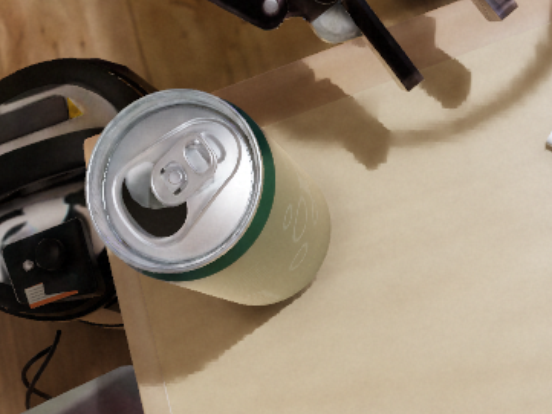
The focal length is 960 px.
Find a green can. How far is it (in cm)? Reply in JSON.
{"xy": [194, 188], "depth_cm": 27.1}
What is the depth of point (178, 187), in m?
0.275
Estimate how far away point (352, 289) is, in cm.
35.8
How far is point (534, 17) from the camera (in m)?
0.372
